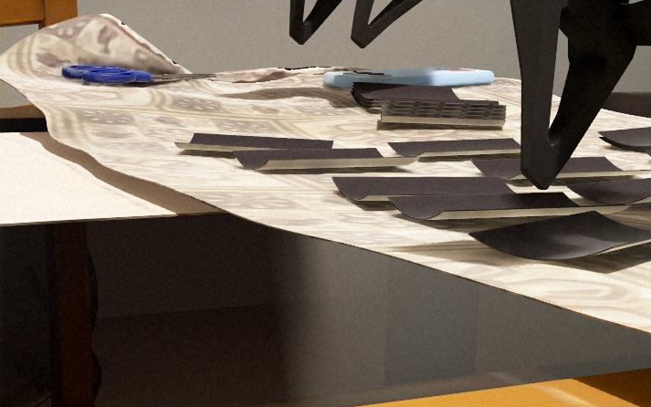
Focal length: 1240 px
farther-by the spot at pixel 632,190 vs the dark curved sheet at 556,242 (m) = 0.166
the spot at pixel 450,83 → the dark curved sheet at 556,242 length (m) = 0.687
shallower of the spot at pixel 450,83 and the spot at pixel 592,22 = spot at pixel 592,22
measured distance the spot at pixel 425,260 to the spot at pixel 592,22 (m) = 0.128
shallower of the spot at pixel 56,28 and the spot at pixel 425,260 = spot at pixel 425,260
